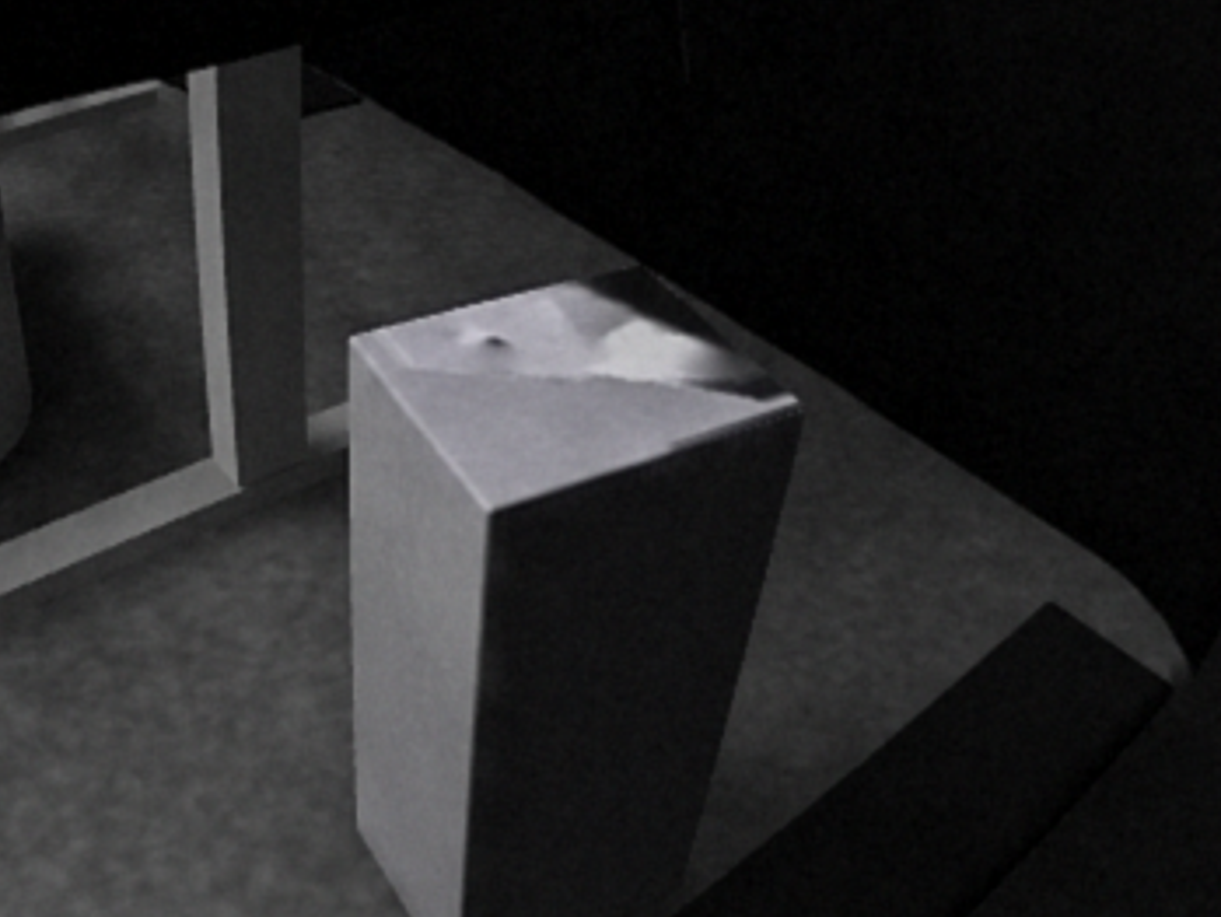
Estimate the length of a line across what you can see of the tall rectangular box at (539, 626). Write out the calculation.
Actual size ≈ 25.4 cm
Endpoints: (354, 626), (752, 626)
Apparent size = 752 - 354 = 398 px
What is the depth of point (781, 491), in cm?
79.2
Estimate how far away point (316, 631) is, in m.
1.230
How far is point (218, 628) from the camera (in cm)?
122.2
